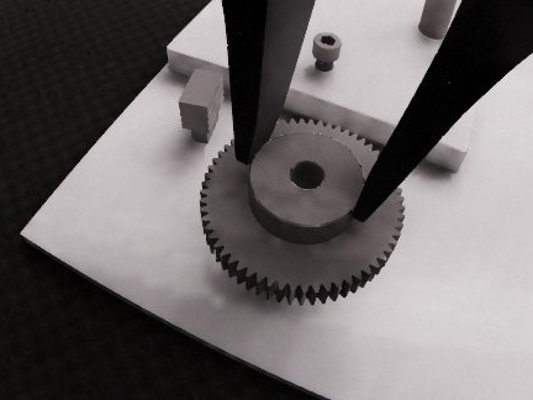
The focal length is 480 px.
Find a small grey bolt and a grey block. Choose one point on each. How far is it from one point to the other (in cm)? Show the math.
Small grey bolt: pixel (325, 50), depth ≈ 20.6 cm
Grey block: pixel (210, 100), depth ≈ 19.1 cm
Difference across the image ≈ 5.6 cm
Depth difference = 20.6 - 19.1 = 1.5 cm
Straight-line distance = sqrt(difference across the image^2 + depth difference^2) = sqrt(5.6^2 + 1.5^2) = 5.8 cm
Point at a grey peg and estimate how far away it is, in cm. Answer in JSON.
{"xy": [432, 17], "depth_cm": 22.5}
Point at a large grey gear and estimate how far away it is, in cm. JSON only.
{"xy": [310, 241], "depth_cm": 13.1}
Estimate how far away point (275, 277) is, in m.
0.127
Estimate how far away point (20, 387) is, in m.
0.151
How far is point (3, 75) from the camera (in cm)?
25.8
